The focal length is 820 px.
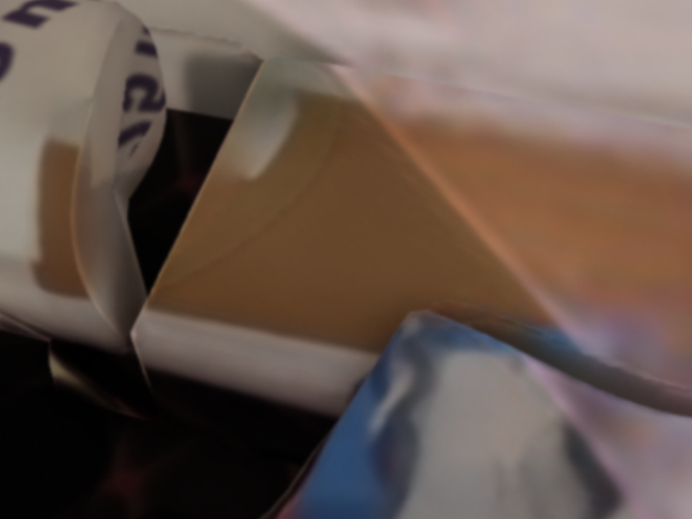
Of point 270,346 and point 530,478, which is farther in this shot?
point 270,346

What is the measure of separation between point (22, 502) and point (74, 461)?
1.7 cm

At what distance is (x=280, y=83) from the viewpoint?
0.899 feet

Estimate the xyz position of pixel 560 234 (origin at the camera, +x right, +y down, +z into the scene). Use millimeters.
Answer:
(61, -7, 236)

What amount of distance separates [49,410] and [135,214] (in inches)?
3.25

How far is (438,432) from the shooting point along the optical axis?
185 mm

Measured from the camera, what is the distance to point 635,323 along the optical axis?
217mm

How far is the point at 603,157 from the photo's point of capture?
0.844 ft

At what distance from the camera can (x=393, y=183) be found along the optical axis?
246 mm

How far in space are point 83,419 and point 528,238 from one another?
0.457ft

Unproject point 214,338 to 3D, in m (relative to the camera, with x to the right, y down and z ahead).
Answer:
(-0.033, 0.020, 0.208)

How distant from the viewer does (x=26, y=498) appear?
22.5cm

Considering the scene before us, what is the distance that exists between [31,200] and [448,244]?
0.111m

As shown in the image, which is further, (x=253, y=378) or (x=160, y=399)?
(x=160, y=399)

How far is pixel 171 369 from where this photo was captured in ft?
0.700

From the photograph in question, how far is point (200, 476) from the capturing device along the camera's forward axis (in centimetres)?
23.2

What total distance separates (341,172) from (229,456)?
0.089m

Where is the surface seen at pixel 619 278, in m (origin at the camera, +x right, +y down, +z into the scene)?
(0.074, 0.005, 0.226)

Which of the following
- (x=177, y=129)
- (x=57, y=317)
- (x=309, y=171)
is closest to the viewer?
(x=57, y=317)

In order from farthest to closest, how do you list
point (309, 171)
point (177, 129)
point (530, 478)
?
point (177, 129), point (309, 171), point (530, 478)

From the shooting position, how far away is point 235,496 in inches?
9.00

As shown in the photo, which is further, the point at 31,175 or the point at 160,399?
the point at 160,399

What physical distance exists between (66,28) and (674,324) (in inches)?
6.95
